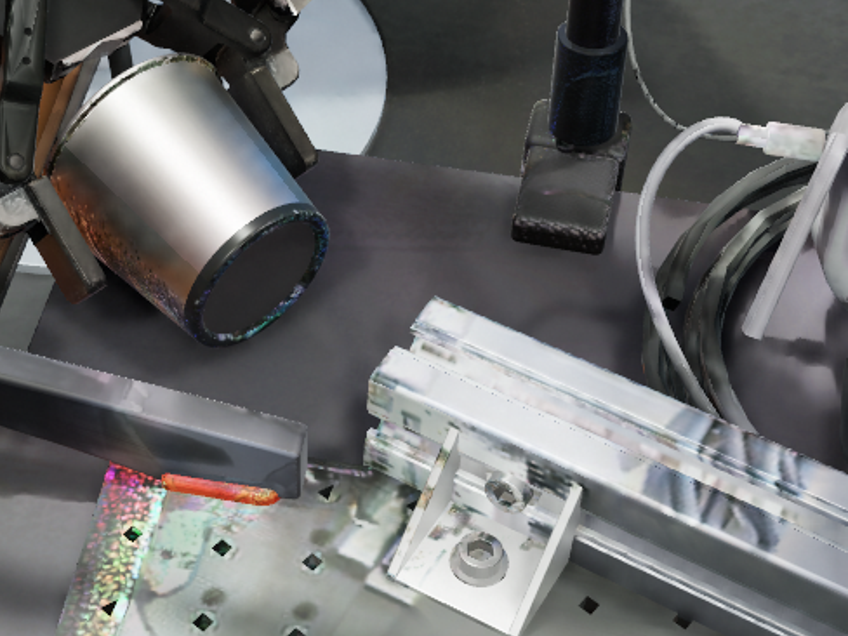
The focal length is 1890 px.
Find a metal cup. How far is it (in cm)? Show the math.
Location: (176, 238)
Endpoints: (100, 87), (272, 324)
Apparent size = √((272 - 100)² + (324 - 87)²) = 293 px
True size ≈ 9.1 cm
Depth = focal length × true size / apparent size = 1890 × 9.1 / 293 = 58.7 cm
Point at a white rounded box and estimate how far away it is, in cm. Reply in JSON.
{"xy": [831, 249], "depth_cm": 52.4}
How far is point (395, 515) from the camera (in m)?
0.53
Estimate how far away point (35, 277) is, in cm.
169.6
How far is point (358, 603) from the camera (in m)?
0.51
